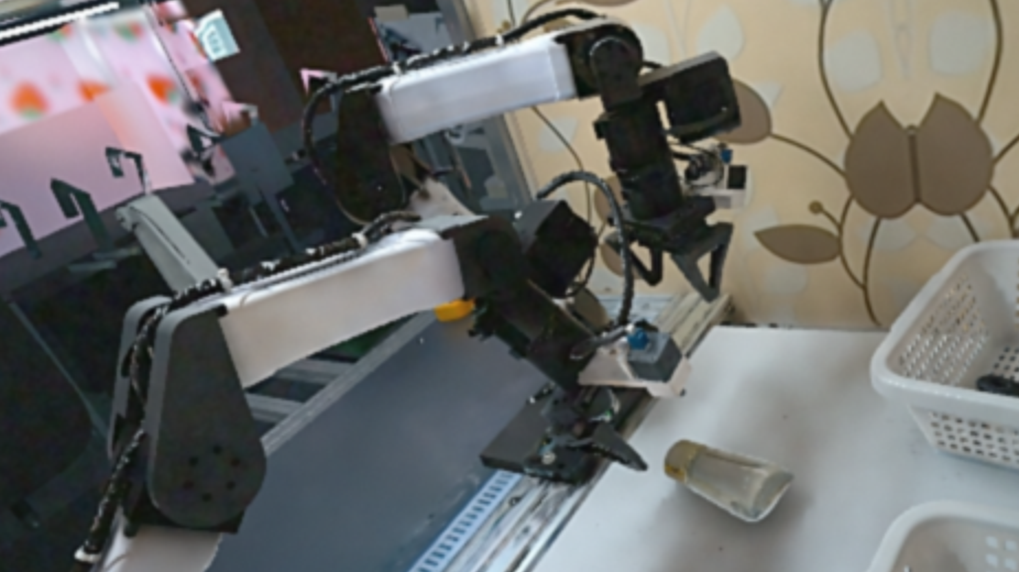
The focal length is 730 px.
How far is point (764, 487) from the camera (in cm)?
64.5
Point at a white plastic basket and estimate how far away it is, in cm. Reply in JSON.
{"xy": [912, 542], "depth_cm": 47.3}
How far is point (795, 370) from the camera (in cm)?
84.2
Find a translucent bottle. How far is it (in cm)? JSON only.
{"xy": [718, 467], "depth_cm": 67.4}
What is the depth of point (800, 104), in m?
0.84
